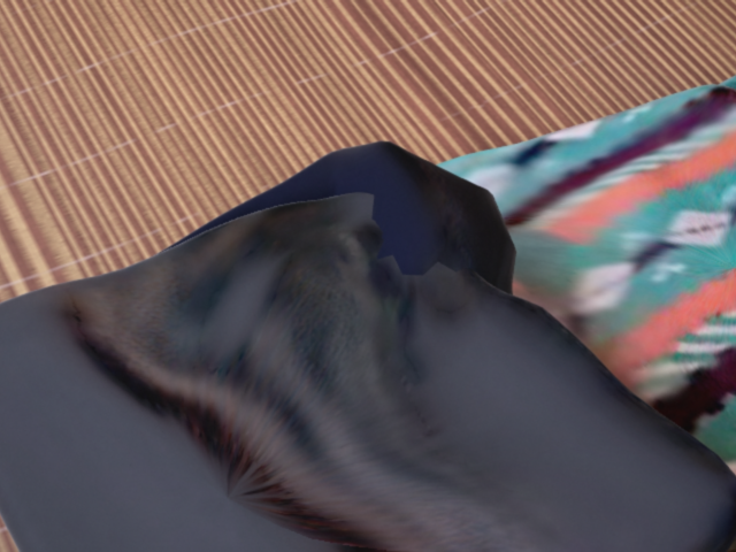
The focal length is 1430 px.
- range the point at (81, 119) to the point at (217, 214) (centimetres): 13.7
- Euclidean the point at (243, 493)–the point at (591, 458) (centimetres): 15.5
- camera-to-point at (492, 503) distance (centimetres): 61.7
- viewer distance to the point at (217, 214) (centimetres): 94.2
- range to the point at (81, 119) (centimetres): 100.1
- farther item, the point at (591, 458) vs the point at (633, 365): point at (633, 365)
